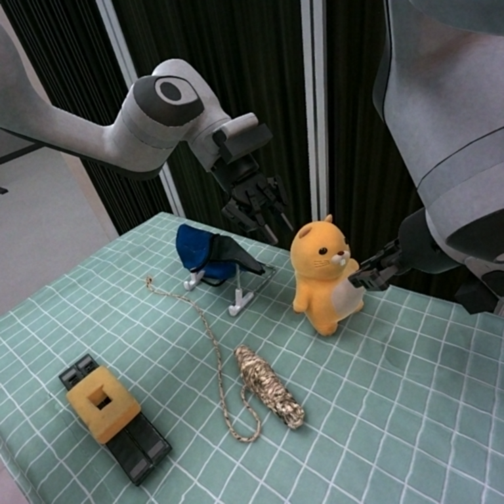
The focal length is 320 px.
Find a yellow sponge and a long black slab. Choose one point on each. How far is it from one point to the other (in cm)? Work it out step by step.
Yellow sponge: pixel (81, 393), depth: about 50.2 cm
Long black slab: pixel (125, 448), depth: about 45.4 cm
Gap across the image: about 10.6 cm
Depth gap = 50.2 - 45.4 = 4.8 cm
Total distance = sqrt(gap across the image^2 + depth gap^2) = sqrt(10.6^2 + 4.8^2) = 11.6 cm
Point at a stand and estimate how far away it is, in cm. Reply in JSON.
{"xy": [239, 301], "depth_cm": 63.9}
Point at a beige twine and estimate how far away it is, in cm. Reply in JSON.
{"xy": [256, 434], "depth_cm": 45.2}
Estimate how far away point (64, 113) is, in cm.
47.2
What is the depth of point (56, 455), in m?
0.479
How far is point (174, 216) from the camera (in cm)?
98.4
